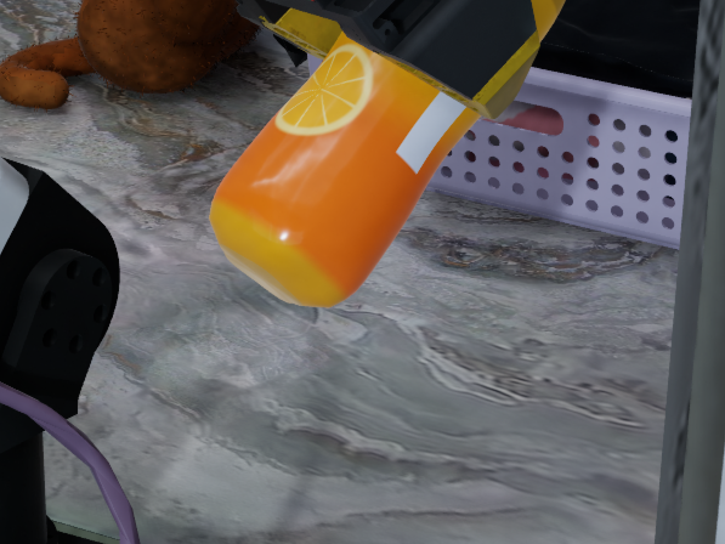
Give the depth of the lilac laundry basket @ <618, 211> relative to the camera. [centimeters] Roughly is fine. Approx. 115 cm
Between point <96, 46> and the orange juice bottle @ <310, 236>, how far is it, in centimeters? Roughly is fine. Approx. 49 cm
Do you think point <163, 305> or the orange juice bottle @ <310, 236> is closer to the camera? The orange juice bottle @ <310, 236>
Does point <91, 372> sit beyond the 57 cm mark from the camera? Yep
